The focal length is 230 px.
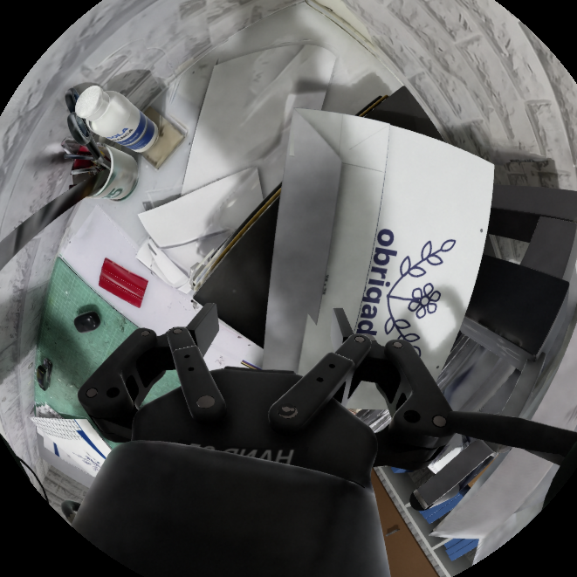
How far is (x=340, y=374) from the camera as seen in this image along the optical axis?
3.13 inches

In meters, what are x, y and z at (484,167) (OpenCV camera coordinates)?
(0.229, -0.140, 0.177)

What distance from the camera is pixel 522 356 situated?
6.65 inches

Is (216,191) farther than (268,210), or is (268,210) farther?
(216,191)

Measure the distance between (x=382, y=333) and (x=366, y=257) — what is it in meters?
0.10

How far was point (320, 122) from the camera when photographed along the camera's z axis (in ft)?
0.62

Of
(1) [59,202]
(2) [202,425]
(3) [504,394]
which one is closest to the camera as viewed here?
(2) [202,425]

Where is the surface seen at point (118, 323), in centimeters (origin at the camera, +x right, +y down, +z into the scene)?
(-34.6, 7.5, 38.3)

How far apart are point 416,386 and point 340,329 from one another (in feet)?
0.18

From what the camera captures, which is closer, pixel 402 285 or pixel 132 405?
pixel 132 405

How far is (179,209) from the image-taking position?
33.5cm

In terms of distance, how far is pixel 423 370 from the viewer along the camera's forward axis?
81mm

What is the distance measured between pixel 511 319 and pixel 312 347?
25.5 cm

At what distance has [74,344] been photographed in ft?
1.22

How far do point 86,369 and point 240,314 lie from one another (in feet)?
1.59

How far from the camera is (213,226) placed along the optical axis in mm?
359

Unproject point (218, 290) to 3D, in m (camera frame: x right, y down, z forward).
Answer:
(-0.081, 0.002, 0.262)

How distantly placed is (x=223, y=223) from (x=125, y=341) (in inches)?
11.76

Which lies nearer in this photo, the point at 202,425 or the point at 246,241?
the point at 202,425

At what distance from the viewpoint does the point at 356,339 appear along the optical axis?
0.11 meters

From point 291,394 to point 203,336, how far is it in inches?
3.13

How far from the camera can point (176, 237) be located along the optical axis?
0.35 metres

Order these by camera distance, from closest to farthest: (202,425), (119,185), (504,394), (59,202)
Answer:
(202,425) < (59,202) < (504,394) < (119,185)
